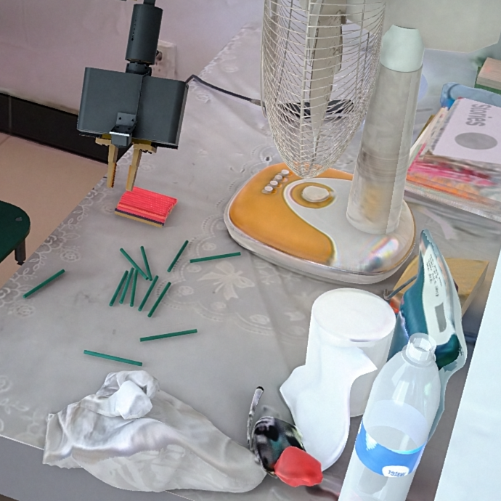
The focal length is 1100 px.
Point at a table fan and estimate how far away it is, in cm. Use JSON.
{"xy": [454, 3], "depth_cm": 135.9}
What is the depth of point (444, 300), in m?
1.276
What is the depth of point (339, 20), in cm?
139.6
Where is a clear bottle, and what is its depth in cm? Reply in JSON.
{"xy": [394, 434], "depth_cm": 107.1}
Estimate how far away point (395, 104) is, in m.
1.438
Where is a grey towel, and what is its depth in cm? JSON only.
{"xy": [132, 409], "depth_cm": 120.0}
